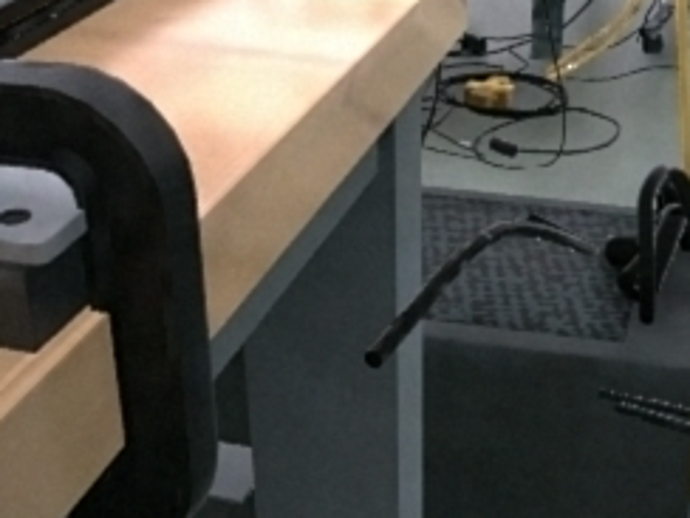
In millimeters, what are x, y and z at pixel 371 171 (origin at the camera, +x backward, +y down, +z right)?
(-544, -37, 12)

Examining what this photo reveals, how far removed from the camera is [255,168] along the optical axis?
1.217 ft

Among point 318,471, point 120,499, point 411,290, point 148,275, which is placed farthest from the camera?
point 318,471

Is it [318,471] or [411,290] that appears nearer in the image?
[411,290]

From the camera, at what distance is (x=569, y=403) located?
84.5 cm

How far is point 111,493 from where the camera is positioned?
0.329 meters

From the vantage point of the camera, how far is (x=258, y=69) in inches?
17.26

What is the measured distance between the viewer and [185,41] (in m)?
0.466

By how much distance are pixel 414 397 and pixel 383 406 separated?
0.030 m

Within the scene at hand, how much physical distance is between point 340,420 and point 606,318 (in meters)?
0.304

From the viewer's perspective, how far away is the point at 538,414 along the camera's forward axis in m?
0.856

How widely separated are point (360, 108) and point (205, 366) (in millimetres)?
172

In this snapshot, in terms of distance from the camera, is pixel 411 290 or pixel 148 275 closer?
pixel 148 275

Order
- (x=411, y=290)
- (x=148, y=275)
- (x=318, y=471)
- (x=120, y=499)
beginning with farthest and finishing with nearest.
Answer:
(x=318, y=471), (x=411, y=290), (x=120, y=499), (x=148, y=275)

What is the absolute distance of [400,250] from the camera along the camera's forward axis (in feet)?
1.879

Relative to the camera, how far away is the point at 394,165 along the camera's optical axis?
0.548 metres

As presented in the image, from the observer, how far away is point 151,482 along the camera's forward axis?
323mm

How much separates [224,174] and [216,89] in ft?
0.221

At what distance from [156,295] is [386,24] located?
216mm

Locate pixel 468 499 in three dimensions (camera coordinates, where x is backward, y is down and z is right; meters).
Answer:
(-0.906, 0.169, 0.087)

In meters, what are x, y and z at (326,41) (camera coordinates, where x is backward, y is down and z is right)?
(-0.464, -0.078, -0.006)

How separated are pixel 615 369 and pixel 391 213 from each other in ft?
1.047
